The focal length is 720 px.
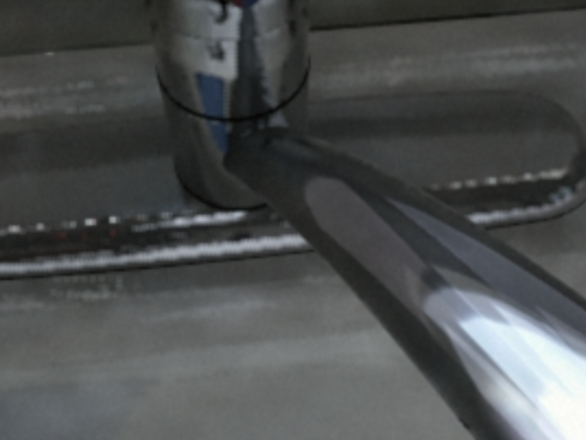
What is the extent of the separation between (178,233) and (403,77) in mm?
116

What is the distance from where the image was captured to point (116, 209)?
23.8 cm

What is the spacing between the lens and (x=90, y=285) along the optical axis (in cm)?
23.9

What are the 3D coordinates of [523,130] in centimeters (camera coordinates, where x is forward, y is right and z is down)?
(26.0, 8.2, -3.2)

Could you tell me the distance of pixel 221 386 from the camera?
251 millimetres

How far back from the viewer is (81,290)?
0.24m

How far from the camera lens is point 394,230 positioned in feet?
0.41

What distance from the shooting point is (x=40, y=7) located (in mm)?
316

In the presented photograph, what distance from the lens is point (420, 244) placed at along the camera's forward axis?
0.390ft

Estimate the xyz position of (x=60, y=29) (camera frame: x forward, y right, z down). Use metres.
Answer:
(0.318, -0.105, -0.086)

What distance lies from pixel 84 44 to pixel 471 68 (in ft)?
0.55

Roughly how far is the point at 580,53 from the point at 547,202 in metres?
0.08

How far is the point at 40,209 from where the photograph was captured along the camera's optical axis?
238 mm

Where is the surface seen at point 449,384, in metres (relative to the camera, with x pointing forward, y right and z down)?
(0.096, 0.020, 0.021)

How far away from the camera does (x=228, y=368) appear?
0.24m
